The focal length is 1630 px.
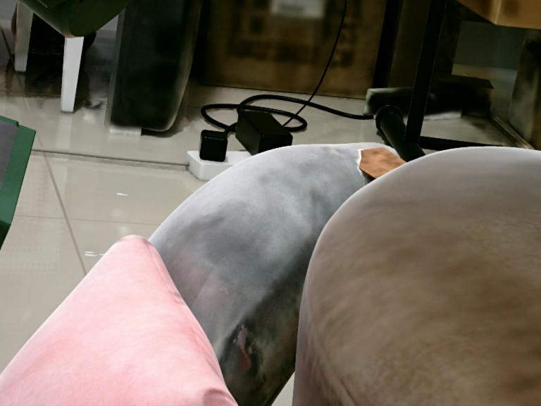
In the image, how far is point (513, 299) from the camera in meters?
0.86

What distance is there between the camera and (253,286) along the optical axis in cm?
106.6

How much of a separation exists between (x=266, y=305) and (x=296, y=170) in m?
0.12

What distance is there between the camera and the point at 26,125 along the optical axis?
249.6 cm

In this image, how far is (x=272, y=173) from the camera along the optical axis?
1143mm

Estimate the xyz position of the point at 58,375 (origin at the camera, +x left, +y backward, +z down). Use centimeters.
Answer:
(12.1, -93.1, 9.8)

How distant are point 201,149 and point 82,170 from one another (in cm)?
17.5

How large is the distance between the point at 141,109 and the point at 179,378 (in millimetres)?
1679

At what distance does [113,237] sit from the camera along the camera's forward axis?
2.08 m

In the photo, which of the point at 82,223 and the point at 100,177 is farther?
the point at 100,177

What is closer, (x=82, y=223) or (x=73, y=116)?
(x=82, y=223)

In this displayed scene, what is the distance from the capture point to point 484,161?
1.12 meters

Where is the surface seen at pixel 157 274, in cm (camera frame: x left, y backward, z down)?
(7.2, -104.0, 4.6)

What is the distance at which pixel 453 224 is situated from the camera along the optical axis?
96.6 cm

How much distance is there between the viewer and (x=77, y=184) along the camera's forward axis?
89.14 inches

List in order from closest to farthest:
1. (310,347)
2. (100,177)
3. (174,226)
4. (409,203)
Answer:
(310,347) → (409,203) → (174,226) → (100,177)

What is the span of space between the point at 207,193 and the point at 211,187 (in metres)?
0.01
